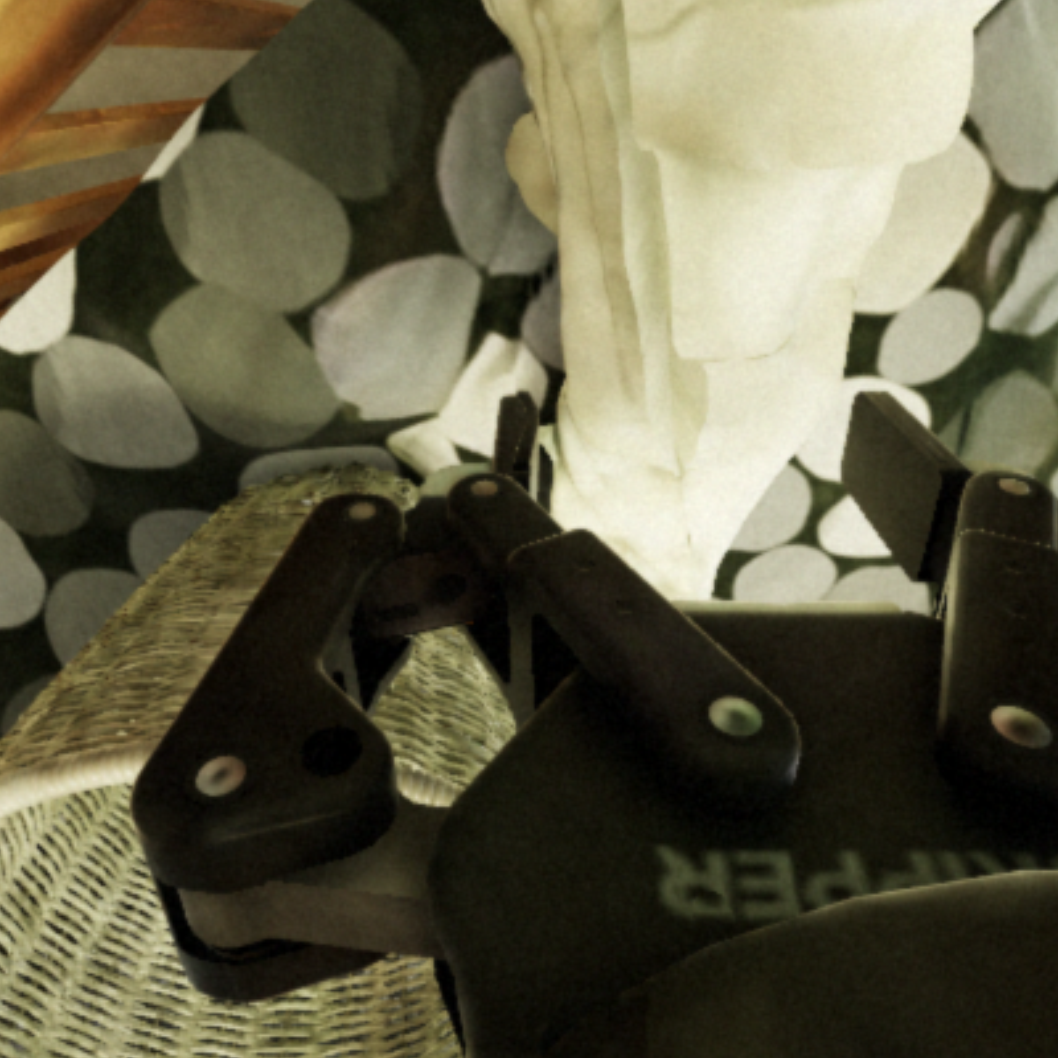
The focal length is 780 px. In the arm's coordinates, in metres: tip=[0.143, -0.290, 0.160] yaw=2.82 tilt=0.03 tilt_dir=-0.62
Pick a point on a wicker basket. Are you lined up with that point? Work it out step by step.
Wicker basket: pixel (146, 636)
Going straight down, the gripper lands at: (636, 278)
Offset right in the image: about -0.193 m
Offset up in the image: about -0.135 m
Image right, in the arm's axes = (cos(yaw), sin(yaw)) = (cos(2.82), sin(2.82)) = (-0.949, 0.316)
Image up, in the arm's axes = (-sin(yaw), cos(yaw)) = (-0.316, -0.949)
Move = offset right * image right + offset up * image up = -0.193 * (-0.949, 0.316) + (-0.135) * (-0.316, -0.949) = (0.226, 0.067) m
Goal = tip + move = (0.143, -0.290) + (0.226, 0.067) = (0.369, -0.223) m
Length of the move = sqrt(0.226^2 + 0.067^2) = 0.236 m
Lined up (within 0.02 m)? 0.236 >= 0.02, so no
